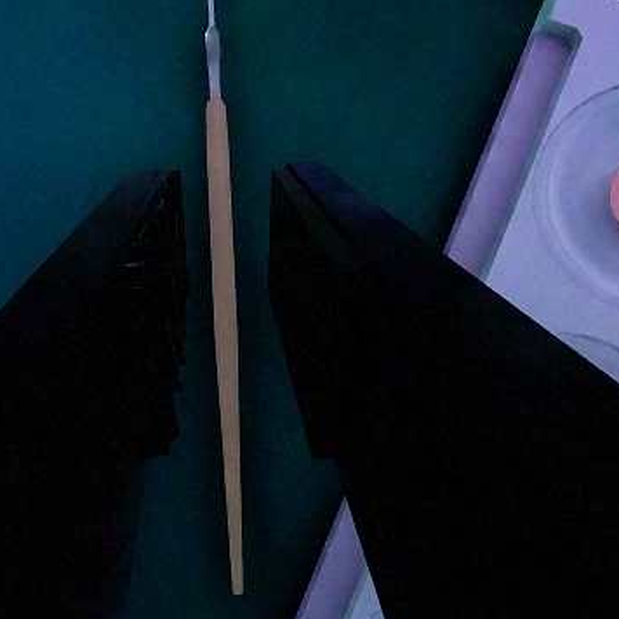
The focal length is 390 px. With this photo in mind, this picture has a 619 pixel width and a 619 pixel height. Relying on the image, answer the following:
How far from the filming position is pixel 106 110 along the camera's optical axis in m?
0.097

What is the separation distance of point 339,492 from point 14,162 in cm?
12.9

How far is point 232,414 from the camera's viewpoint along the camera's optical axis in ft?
0.309

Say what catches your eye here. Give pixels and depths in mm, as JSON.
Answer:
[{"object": "hooked pick", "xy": [221, 291], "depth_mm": 95}]

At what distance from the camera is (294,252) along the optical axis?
0.056m

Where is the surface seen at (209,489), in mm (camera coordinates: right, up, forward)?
(-31, -47, 97)

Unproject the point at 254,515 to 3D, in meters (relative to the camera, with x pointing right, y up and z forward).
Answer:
(-0.019, -0.053, 0.099)

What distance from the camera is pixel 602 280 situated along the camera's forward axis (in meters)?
0.110

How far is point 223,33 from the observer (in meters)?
0.106

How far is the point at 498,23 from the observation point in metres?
0.122

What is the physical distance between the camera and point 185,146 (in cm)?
10.2

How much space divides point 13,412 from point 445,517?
0.028m

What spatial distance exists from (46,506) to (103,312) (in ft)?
0.053

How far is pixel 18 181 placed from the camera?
9.0cm
